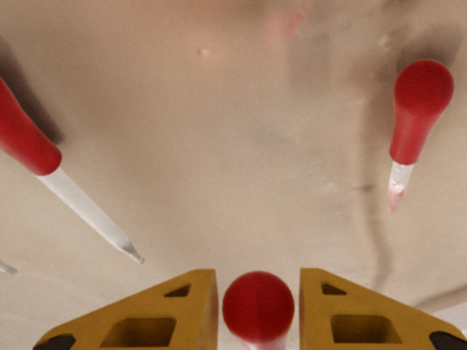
**How much more forward travel do the fingers need to be level with the red rubber bulb located at [18, 145]? Use centimetres. Return JSON.**
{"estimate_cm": 3.4}

**From fingertips to the tube located at [60, 185], what's the distance? Use centimetres. Return JSON.**
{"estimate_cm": 7.7}

**How far should you strafe to line up with the red rubber bulb located at [18, 145]? Use centimetres. Return JSON. Use signs: + is right.**
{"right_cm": -6.3}

